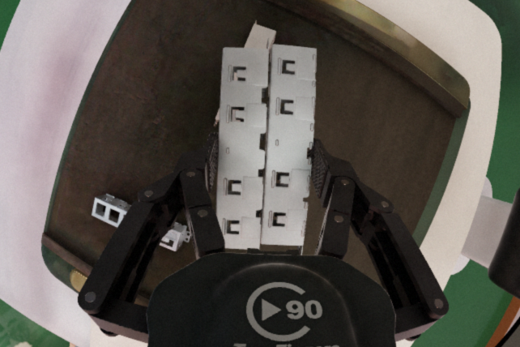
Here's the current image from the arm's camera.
Which direction and how far sideways to align the fingertips with pixel (481, 106)? Measure in cm. Leave out the unit. Positive means left. -> -40
Before grasping pixel (133, 70), does the gripper need to go left? True or false? -> True
Along the gripper's forward direction, how far do the fingertips have left to pixel (133, 70)? Measure in cm. Leave out the unit. -> 19
Pixel (481, 106): still ahead of the fingertips after they advance 13 centimeters in the direction they face? True or false? -> True
